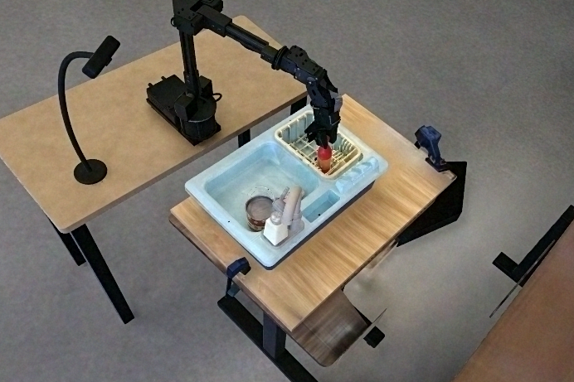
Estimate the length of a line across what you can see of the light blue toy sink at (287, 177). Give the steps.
Real size ≈ 26.7 cm
Edge pixels: (254, 137), (326, 224)
Apparent size = √((326 - 254)² + (224 - 137)²) = 113 px
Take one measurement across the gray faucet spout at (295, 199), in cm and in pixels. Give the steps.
Real size ≈ 7.9 cm
Edge pixels: (288, 225), (300, 185)
Apparent size = √((300 - 288)² + (225 - 185)²) = 42 px
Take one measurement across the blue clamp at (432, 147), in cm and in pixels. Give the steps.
Real size ≈ 13.2 cm
Edge pixels: (419, 128), (448, 169)
Apparent size = √((448 - 419)² + (169 - 128)²) = 50 px
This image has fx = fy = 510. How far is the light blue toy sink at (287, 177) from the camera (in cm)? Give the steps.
Depth = focal length · real size / apparent size = 510 · 26.7 / 113 = 120.5 cm
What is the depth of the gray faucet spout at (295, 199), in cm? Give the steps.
Depth = focal length · real size / apparent size = 510 · 7.9 / 42 = 95.9 cm
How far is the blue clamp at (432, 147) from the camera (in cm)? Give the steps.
Depth = focal length · real size / apparent size = 510 · 13.2 / 50 = 134.6 cm
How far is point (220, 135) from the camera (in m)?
1.325
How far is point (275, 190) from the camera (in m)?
1.181
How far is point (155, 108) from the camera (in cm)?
131.8
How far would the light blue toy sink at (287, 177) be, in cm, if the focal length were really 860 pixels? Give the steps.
Depth = focal length · real size / apparent size = 860 · 26.7 / 113 = 203.2 cm
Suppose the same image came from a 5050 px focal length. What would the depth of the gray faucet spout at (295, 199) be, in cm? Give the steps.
Depth = focal length · real size / apparent size = 5050 · 7.9 / 42 = 949.9 cm
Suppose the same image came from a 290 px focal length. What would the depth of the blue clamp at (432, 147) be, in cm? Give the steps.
Depth = focal length · real size / apparent size = 290 · 13.2 / 50 = 76.6 cm
